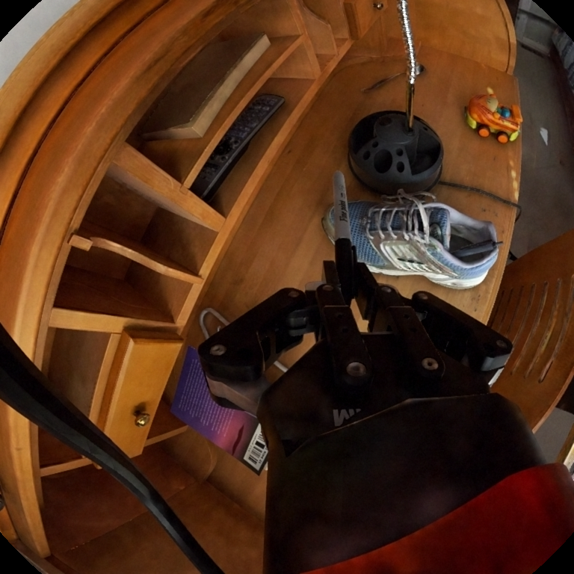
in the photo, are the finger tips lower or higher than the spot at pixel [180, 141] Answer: lower
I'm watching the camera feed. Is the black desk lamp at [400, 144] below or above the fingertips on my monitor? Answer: above
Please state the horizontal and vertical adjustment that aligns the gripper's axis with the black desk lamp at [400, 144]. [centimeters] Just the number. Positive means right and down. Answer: (+12.3, -10.9)
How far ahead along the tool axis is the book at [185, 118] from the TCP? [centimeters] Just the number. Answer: 10.2
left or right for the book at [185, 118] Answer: left
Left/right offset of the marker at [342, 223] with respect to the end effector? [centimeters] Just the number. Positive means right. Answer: +0.2
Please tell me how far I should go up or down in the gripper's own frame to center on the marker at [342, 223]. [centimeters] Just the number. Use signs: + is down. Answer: -2.9
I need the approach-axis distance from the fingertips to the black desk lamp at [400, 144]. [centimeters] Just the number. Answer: 22.7
